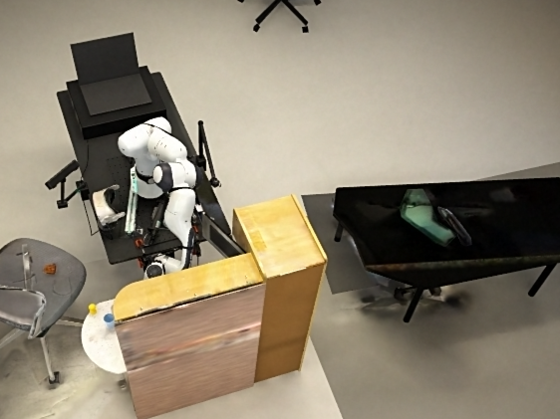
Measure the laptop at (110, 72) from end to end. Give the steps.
True size ≈ 37.6 cm
Opposite edges: (103, 38), (119, 110)
Apparent size = √((119 - 103)² + (110 - 38)²) = 74 px
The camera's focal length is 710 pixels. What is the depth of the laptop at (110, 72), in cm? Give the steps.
Distance from the camera = focal length × true size / apparent size = 710 × 37.6 / 74 = 360.8 cm
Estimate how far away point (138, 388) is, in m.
3.314
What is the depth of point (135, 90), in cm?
377.6
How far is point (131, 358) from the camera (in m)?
3.060
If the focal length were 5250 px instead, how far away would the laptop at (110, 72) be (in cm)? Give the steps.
Distance from the camera = focal length × true size / apparent size = 5250 × 37.6 / 74 = 2667.6 cm
